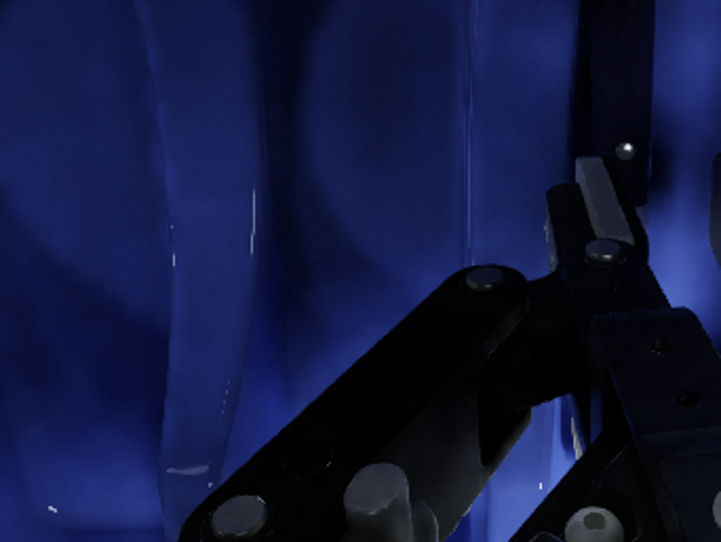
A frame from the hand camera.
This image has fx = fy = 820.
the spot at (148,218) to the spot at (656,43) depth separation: 0.037 meters
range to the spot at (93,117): 0.193 meters
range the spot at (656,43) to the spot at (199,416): 0.126 meters
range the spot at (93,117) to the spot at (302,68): 0.048 meters
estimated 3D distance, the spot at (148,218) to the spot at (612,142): 0.108 meters
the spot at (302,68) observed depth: 0.181 meters
